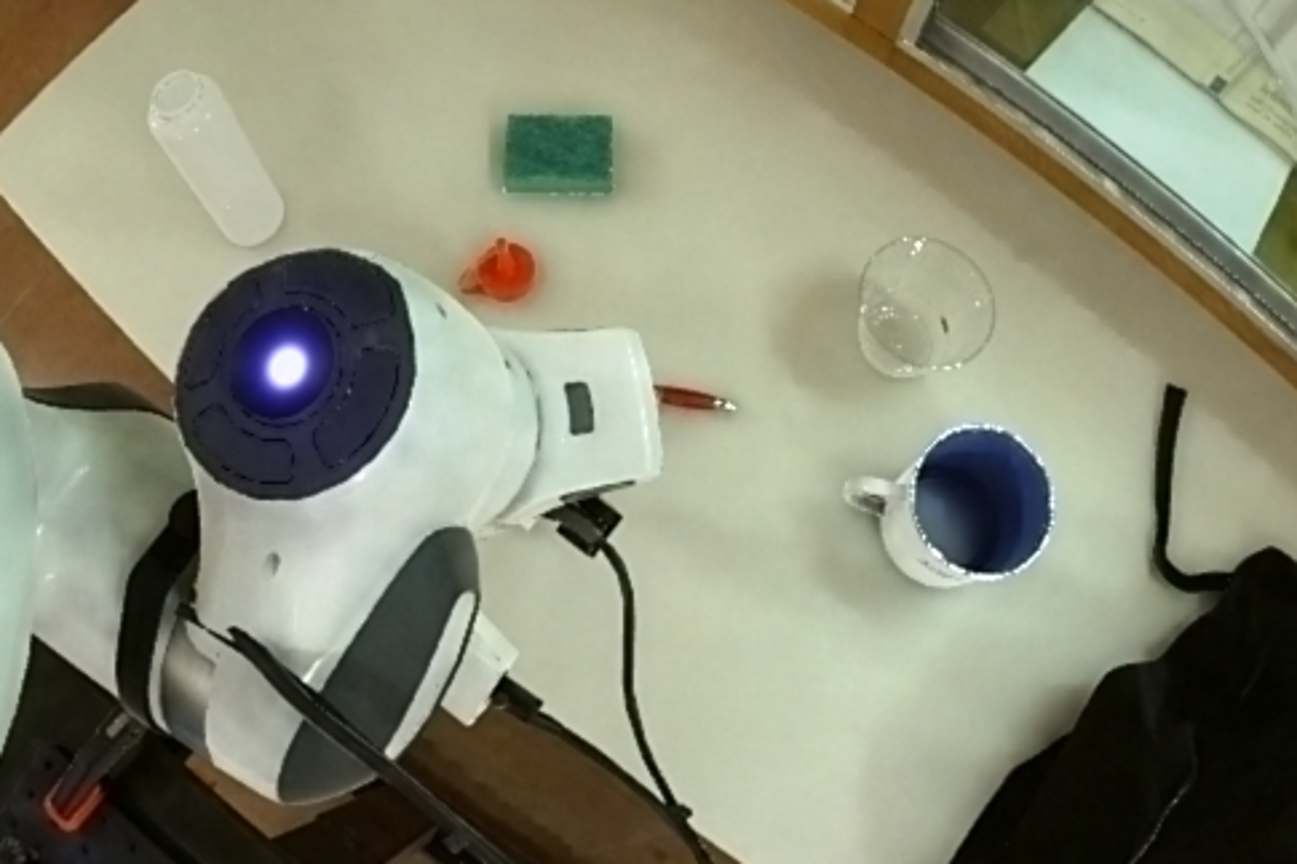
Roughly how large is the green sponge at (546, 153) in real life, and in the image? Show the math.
Actual span ≈ 8.0 cm
Edges: (505, 152), (612, 155)
Span in the image = √((612 - 505)² + (155 - 152)²) = 107 px
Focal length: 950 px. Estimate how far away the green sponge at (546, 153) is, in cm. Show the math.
Depth = focal length · actual span / span in the image = 950 · 8.0 / 107 = 71.0 cm
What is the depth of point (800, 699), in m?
0.608
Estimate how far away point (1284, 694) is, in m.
0.621
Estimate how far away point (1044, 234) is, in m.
0.734
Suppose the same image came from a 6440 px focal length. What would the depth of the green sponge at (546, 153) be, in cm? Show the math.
Depth = focal length · actual span / span in the image = 6440 · 8.0 / 107 = 481.5 cm
